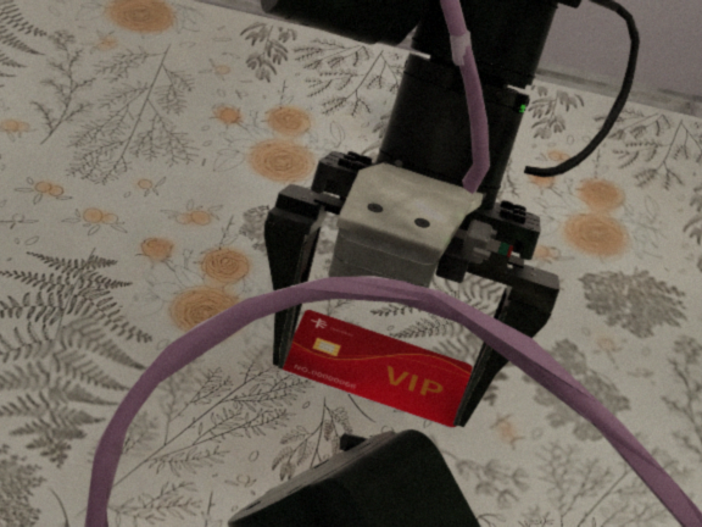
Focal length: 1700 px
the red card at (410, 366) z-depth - 810 mm
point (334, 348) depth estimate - 807 mm
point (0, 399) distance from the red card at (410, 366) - 212 mm
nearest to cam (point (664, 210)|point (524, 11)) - point (524, 11)
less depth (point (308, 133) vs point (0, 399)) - point (0, 399)
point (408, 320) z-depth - 949 mm
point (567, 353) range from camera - 947 mm
